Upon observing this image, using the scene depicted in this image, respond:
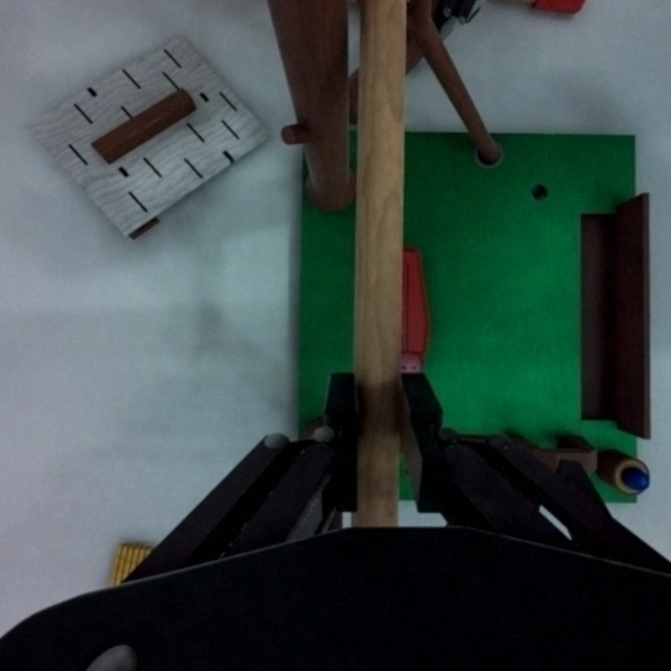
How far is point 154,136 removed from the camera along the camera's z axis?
0.737ft

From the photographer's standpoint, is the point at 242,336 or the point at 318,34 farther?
the point at 242,336

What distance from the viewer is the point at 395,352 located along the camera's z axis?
9.3cm

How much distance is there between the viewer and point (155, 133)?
22.3 centimetres

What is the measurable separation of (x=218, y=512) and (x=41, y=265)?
0.282 m

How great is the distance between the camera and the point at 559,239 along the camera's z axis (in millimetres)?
215

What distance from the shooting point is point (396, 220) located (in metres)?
0.092

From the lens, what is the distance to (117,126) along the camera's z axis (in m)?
0.213

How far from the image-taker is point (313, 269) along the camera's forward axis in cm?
22.3

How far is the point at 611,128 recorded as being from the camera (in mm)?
226

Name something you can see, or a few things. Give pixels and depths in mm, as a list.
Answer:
- ridge pole [388,145]: 91 mm
- prop [443,64]: 141 mm
- square panel [131,172]: 220 mm
- red block [574,1]: 215 mm

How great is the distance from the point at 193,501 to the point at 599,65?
430mm

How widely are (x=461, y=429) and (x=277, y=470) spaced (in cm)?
18.3

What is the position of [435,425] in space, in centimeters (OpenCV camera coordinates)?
(2.3, 2.0, 7.5)

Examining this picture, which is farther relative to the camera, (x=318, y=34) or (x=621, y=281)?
(x=621, y=281)

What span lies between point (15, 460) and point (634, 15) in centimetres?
55.1

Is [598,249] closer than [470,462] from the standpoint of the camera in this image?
No

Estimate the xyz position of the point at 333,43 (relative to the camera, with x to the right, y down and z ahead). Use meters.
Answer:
(0.000, -0.090, 0.099)
